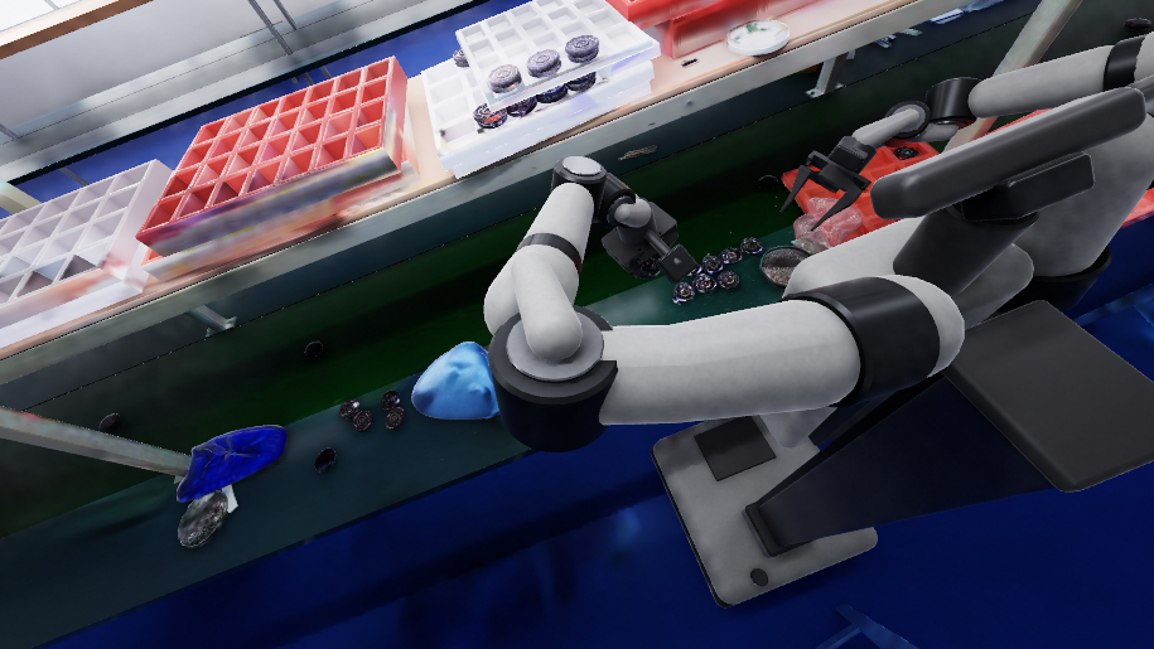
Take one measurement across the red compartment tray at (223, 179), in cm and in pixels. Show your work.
Real size ≈ 41.1 cm
Opposite edges: (155, 202), (404, 111)
Size in the image = √((404 - 155)² + (202 - 111)²) = 265 px
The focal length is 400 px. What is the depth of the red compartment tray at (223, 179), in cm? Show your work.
Distance from the camera = focal length · real size / size in the image = 400 · 41.1 / 265 = 62.0 cm
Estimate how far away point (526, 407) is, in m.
0.241
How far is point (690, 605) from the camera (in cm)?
124.7
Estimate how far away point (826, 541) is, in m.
1.109
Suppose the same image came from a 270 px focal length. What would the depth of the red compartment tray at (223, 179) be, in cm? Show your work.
Distance from the camera = focal length · real size / size in the image = 270 · 41.1 / 265 = 41.9 cm
